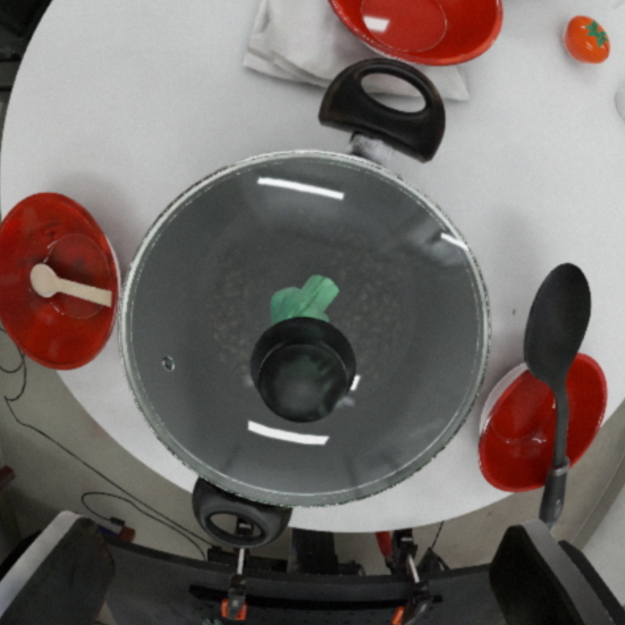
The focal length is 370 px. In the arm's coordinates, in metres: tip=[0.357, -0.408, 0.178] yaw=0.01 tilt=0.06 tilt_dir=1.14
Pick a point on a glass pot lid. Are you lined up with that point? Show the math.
Glass pot lid: pixel (360, 341)
Going straight down, the gripper lands at: (305, 364)
Offset right in the image ≈ 0.030 m
Offset up in the image ≈ 0.002 m
Image right, in the arm's axes = (cos(yaw), sin(yaw)) = (cos(0.01), sin(0.01)) = (1.000, 0.010)
Image up, in the arm's axes = (-sin(yaw), cos(yaw)) = (-0.010, 1.000)
Move = offset right · image right + offset up · image up = 0.030 · (1.000, 0.010) + 0.002 · (-0.010, 1.000) = (0.030, 0.002) m
New position = tip + move = (0.357, -0.408) + (0.030, 0.002) = (0.387, -0.406) m
Length of the move = √(0.030² + 0.002²) = 0.030 m
Lined up (within 0.02 m)? 0.030 ≥ 0.02, so no
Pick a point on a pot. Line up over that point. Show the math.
Pot: pixel (374, 146)
Going straight down, the gripper lands at: (305, 364)
Offset right in the image ≈ 0.043 m
Offset up in the image ≈ 0.117 m
Image right, in the arm's axes = (cos(yaw), sin(yaw)) = (cos(0.01), sin(0.01)) = (1.000, 0.010)
Image up, in the arm's axes = (-sin(yaw), cos(yaw)) = (-0.010, 1.000)
Move = offset right · image right + offset up · image up = 0.043 · (1.000, 0.010) + 0.117 · (-0.010, 1.000) = (0.042, 0.117) m
New position = tip + move = (0.357, -0.408) + (0.042, 0.117) = (0.399, -0.291) m
Length of the move = √(0.042² + 0.117²) = 0.124 m
Lined up to begin with (within 0.02 m)? 0.124 ≥ 0.02, so no
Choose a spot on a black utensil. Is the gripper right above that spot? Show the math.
Black utensil: pixel (543, 345)
Going straight down, the gripper lands at: (305, 364)
Offset right in the image ≈ 0.212 m
Offset up in the image ≈ -0.037 m (as if seen from straight overhead; perspective puts the point's pixel above the landing spot)
Image right, in the arm's axes = (cos(yaw), sin(yaw)) = (cos(0.01), sin(0.01)) = (1.000, 0.010)
Image up, in the arm's axes = (-sin(yaw), cos(yaw)) = (-0.010, 1.000)
Move = offset right · image right + offset up · image up = 0.212 · (1.000, 0.010) + (-0.037) · (-0.010, 1.000) = (0.212, -0.035) m
New position = tip + move = (0.357, -0.408) + (0.212, -0.035) = (0.569, -0.443) m
Length of the move = √(0.212² + (-0.035)²) = 0.215 m
Lined up (within 0.02 m)? 0.215 ≥ 0.02, so no
